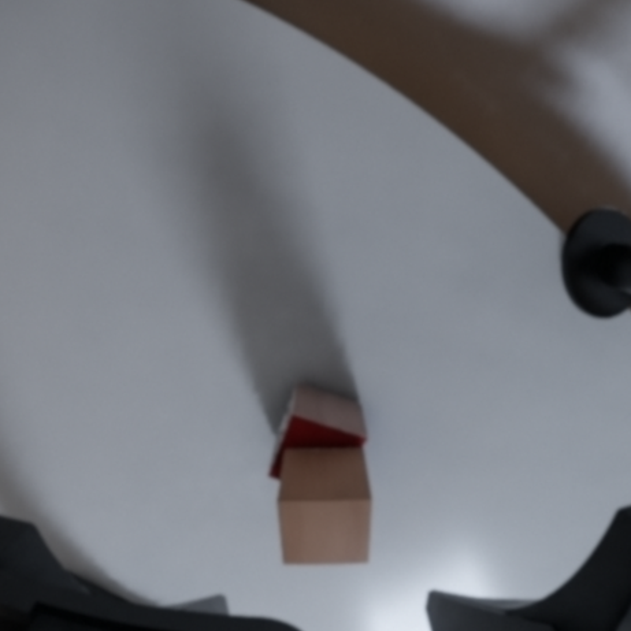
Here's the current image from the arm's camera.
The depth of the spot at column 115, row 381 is 24 centimeters.
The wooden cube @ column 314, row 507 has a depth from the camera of 16 centimeters.
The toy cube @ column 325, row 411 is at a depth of 21 centimeters.
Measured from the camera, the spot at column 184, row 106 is 21 centimeters away.
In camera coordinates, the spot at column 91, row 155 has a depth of 21 centimeters.
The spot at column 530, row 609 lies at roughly 6 centimeters from the camera.
